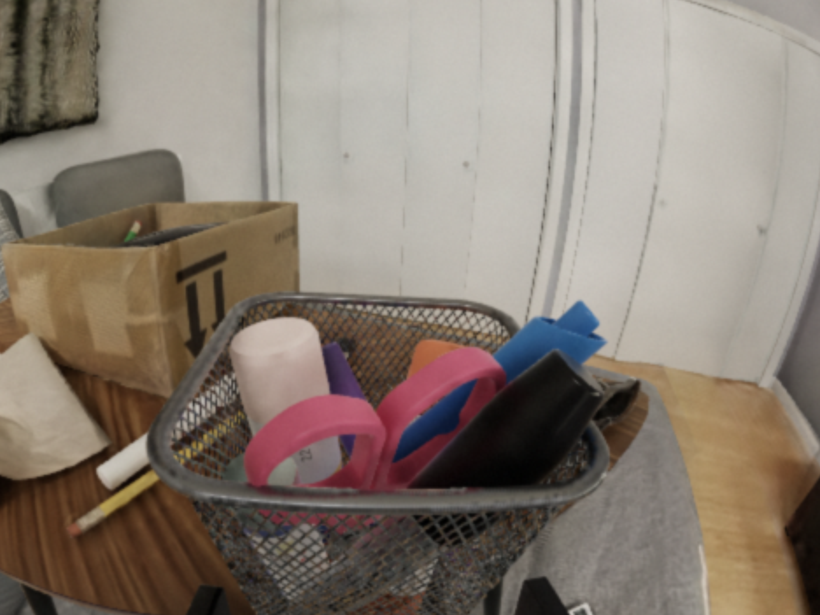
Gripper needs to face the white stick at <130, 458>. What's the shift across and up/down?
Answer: 12.6 cm to the left, 0.2 cm up
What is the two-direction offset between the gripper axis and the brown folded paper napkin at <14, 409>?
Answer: 24.1 cm to the left, 1.1 cm up
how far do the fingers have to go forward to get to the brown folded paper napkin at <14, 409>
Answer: approximately 10.8 cm
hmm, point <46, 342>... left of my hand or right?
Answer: left
